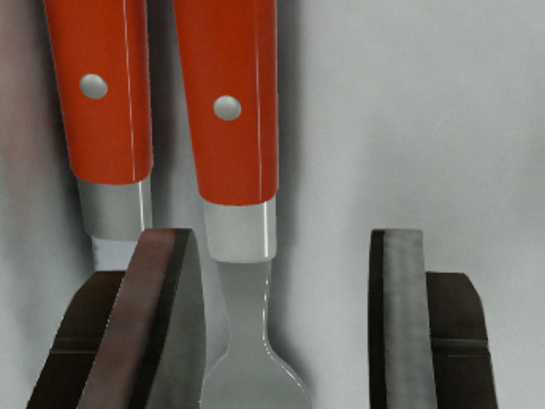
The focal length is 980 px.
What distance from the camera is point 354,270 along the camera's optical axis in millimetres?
190

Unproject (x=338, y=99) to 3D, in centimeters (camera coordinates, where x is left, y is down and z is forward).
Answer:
(-1.1, -1.8, 17.0)

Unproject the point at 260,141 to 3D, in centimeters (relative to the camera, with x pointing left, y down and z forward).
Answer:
(0.2, -1.0, 16.5)

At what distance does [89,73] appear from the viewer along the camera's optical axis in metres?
0.16

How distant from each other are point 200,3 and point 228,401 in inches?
3.62

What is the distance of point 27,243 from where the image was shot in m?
0.17

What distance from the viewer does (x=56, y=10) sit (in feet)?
0.52

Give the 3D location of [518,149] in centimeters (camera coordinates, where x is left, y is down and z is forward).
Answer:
(-4.4, -1.0, 17.1)

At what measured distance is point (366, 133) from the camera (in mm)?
173

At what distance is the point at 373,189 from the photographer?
0.588 ft

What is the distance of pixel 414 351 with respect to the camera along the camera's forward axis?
0.330 feet

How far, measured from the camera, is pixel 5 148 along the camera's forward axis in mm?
161

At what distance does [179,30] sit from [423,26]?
0.130ft

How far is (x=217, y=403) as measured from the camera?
0.21 metres

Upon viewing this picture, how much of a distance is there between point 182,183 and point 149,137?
0.56 inches
